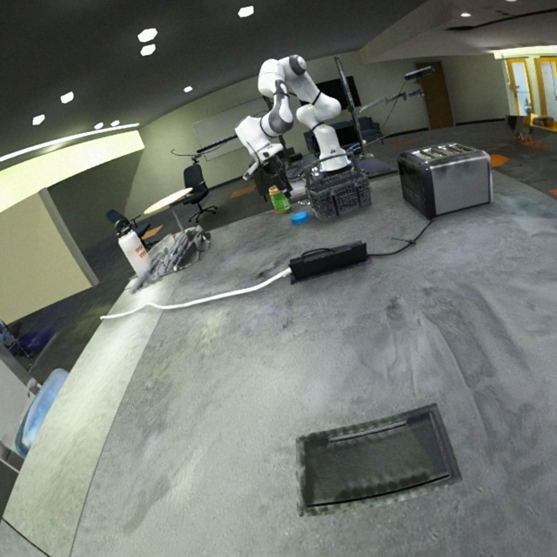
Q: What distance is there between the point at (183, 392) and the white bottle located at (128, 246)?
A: 80.5 cm
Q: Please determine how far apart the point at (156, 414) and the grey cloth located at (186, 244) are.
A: 80.1 cm
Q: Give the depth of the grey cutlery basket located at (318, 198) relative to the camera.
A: 97.1 cm
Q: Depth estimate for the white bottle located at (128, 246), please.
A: 110.2 cm
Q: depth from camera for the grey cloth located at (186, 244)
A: 117.3 cm
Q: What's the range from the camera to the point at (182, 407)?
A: 51.5 cm
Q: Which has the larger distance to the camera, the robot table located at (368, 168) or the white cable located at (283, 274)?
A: the robot table
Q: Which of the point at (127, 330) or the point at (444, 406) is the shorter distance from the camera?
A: the point at (444, 406)
